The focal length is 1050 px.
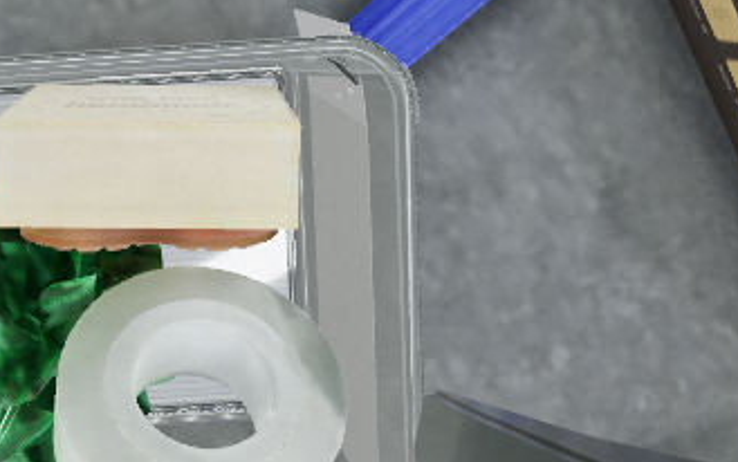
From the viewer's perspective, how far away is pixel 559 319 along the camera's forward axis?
0.25 m

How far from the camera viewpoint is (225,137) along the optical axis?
17.1 cm

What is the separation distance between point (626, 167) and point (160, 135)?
11.6cm

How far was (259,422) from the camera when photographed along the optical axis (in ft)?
0.68

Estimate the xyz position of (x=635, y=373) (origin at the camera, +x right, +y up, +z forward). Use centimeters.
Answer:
(6.0, -3.2, 25.8)

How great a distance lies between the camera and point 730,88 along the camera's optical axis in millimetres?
232

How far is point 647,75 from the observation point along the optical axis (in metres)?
0.24

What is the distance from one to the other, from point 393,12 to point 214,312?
0.07m

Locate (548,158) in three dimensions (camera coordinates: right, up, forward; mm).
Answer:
(39, 16, 239)

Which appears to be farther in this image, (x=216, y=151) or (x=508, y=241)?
(x=508, y=241)

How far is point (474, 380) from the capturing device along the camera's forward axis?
251 mm

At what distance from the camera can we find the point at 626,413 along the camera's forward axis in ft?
0.85

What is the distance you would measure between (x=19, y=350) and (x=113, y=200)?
0.164 ft

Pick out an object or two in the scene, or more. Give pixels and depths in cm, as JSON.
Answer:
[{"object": "tape roll", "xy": [198, 310], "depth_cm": 19.9}, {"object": "wooden block", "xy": [173, 153], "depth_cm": 17.1}]

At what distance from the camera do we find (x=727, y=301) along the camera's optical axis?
0.25 metres

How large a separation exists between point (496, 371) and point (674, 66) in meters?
0.08
